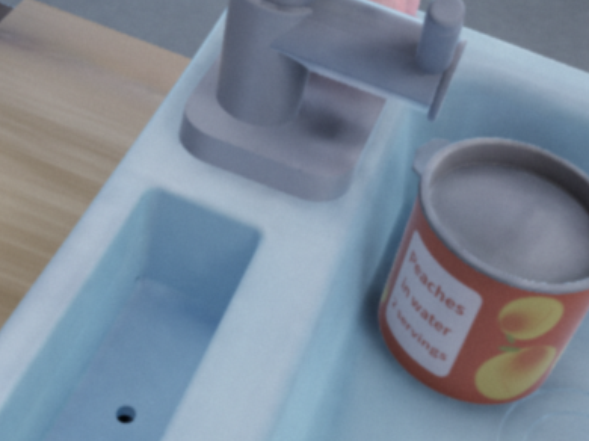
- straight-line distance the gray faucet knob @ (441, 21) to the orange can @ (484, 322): 0.098 meters
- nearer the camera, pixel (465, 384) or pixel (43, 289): pixel (43, 289)
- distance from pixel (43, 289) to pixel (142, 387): 0.047 meters
